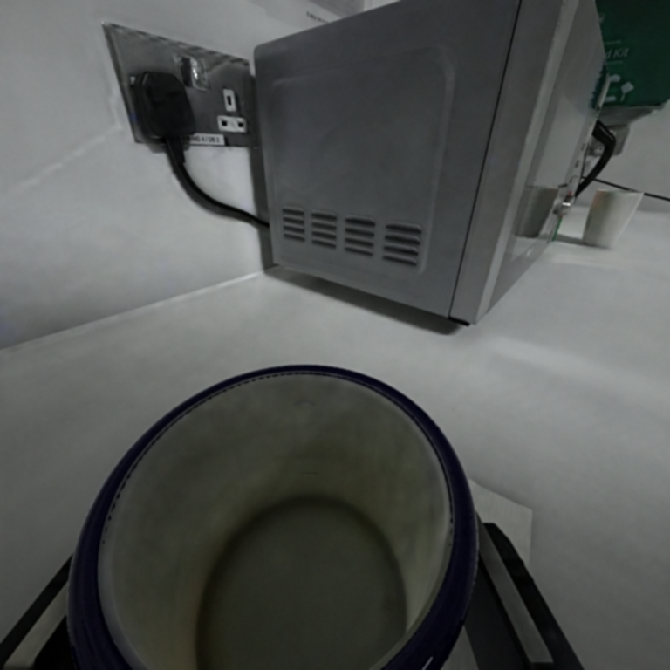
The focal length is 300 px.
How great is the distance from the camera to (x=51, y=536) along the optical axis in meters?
0.140

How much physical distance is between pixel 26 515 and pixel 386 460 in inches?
7.12

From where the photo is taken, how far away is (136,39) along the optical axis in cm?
26.7

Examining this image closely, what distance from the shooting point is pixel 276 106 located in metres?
0.322

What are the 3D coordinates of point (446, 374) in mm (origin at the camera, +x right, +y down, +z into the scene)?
(92, 33, 247)

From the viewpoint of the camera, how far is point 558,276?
45.5 cm

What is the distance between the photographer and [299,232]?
0.371 m

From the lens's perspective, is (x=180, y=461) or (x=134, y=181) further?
(x=134, y=181)

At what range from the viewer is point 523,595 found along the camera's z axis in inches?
2.60

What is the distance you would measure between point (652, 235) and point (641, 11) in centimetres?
66.1

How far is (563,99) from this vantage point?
0.808 feet

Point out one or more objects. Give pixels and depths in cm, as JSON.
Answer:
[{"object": "grey microwave", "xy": [406, 119], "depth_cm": 24.4}, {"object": "white cup", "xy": [606, 203], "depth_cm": 56.7}, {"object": "black power plug", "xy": [155, 114], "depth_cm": 27.9}]

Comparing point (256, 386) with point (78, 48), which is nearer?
point (256, 386)

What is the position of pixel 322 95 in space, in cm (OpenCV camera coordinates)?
(-1.2, -22.6, 28.3)

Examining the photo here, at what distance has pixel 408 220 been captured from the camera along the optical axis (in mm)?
275

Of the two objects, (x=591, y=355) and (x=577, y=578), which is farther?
(x=591, y=355)

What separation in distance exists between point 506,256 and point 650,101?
1.128 meters

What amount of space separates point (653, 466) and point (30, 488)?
34.9cm
